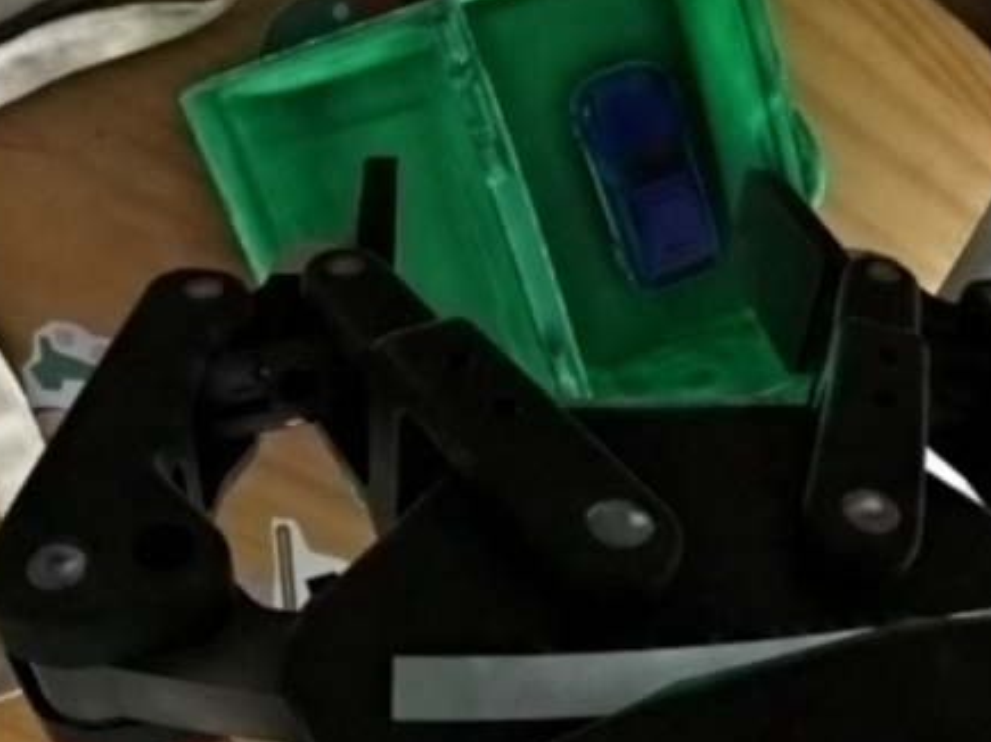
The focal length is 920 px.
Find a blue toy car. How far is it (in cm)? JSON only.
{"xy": [645, 146], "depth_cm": 25.9}
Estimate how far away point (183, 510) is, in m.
0.082
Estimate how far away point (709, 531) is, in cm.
8.3
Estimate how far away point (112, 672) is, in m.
0.075
